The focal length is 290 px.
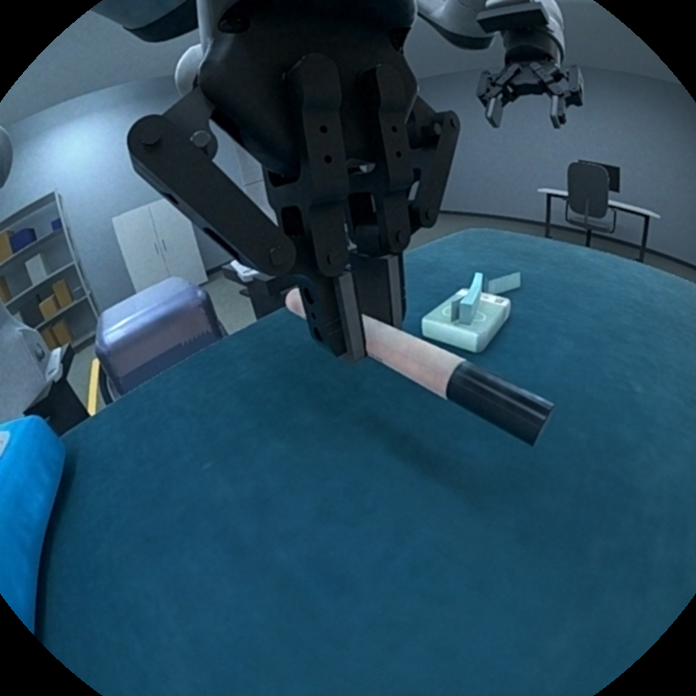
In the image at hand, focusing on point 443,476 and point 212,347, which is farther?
point 212,347

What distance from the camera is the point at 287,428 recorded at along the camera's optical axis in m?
0.181

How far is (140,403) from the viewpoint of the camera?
22.0 centimetres

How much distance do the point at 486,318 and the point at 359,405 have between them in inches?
5.04

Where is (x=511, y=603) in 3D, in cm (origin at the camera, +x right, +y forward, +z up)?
(6.6, 7.3, -10.3)

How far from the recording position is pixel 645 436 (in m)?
0.113

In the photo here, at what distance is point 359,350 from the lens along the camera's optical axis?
0.362 feet

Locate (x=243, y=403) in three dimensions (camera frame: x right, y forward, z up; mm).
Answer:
(-78, 206, -41)

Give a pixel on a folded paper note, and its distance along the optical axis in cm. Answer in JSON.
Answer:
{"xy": [501, 282], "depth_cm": 29.9}

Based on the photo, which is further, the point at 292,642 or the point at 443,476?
the point at 443,476

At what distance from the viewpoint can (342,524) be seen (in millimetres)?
122

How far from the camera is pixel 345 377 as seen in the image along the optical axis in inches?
8.55

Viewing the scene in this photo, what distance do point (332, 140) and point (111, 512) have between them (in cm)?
22.8

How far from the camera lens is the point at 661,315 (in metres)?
0.214

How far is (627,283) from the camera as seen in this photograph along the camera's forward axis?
0.296 m

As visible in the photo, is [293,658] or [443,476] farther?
[443,476]

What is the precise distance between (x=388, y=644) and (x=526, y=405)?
0.339 ft

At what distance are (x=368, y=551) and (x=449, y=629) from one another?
2.03 inches
